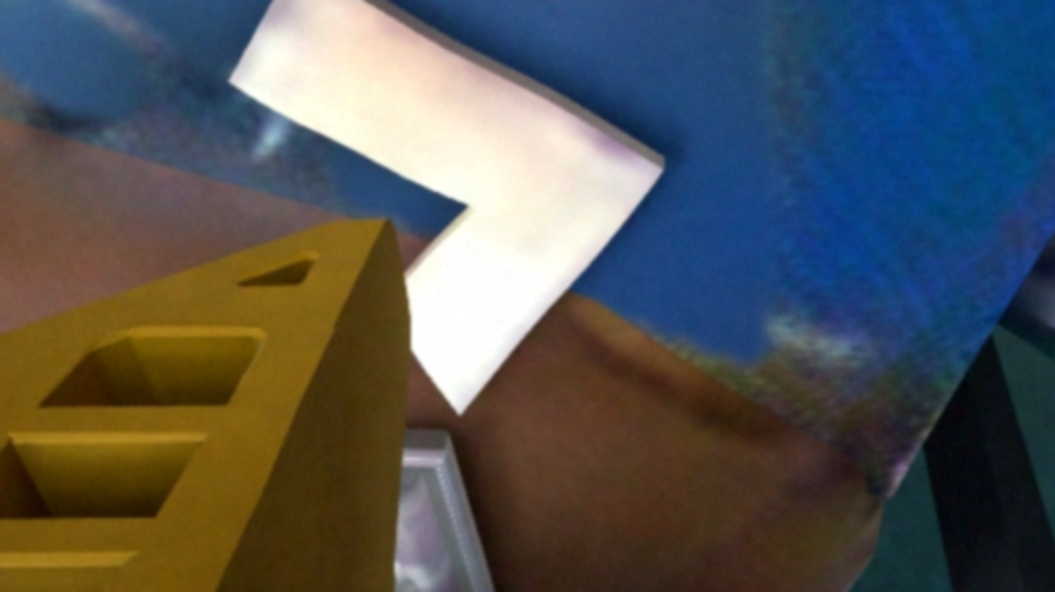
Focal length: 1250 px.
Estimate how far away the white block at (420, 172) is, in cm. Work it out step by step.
Physical size ≈ 7.5 cm
Opposite edges: (252, 38), (565, 288)
Apparent size = √((565 - 252)² + (288 - 38)²) = 401 px
Distance from the camera = focal length · physical size / apparent size = 1250 · 7.5 / 401 = 23.4 cm
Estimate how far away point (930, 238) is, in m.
0.245
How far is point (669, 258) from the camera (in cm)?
25.1
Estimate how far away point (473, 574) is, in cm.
28.2
